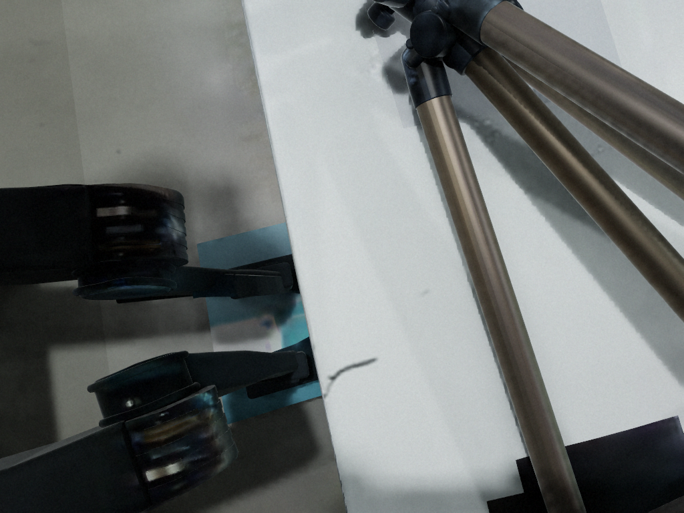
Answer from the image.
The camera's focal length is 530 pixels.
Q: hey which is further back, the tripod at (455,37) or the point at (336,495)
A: The point at (336,495)
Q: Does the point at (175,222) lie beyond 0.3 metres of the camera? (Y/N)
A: Y
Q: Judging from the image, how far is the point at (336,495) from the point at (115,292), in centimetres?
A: 68 centimetres
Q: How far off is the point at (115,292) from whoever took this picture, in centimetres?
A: 51 centimetres
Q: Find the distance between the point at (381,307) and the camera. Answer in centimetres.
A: 31 centimetres
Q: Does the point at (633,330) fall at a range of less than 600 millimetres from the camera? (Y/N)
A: Y
